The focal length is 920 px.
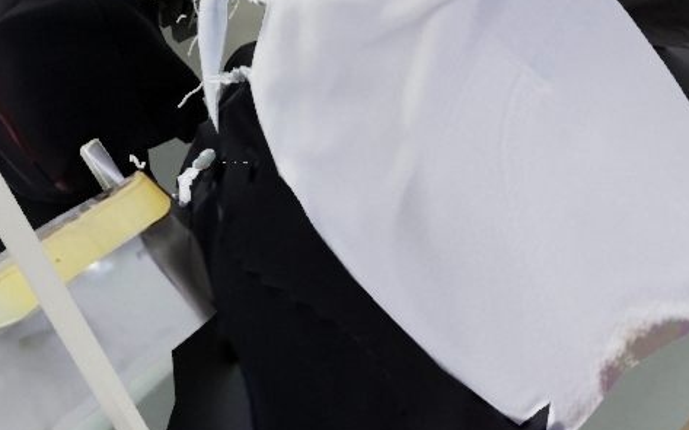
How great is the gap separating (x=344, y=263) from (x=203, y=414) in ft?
0.498

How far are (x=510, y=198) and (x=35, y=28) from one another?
0.972ft

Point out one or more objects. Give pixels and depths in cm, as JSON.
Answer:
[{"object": "garments", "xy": [539, 85], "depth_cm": 37.7}]

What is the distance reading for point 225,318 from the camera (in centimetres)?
47.7

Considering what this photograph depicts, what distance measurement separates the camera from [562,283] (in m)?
0.388

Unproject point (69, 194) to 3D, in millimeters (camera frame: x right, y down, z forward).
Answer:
(-156, -12, 529)

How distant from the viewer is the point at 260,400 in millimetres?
494

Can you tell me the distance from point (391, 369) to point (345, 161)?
0.107 metres

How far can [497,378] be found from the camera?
0.404m

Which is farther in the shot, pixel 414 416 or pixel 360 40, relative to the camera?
pixel 414 416

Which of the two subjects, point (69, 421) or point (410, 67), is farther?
point (69, 421)

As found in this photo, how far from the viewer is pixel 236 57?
1.814ft

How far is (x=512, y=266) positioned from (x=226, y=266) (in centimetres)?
15.1

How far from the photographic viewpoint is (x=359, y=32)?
1.320 ft

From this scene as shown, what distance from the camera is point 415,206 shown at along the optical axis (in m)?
0.387

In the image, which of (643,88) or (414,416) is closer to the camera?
(643,88)

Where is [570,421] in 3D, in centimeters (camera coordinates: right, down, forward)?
(10.0, 9.1, 40.3)

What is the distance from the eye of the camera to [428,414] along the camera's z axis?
43.0 cm
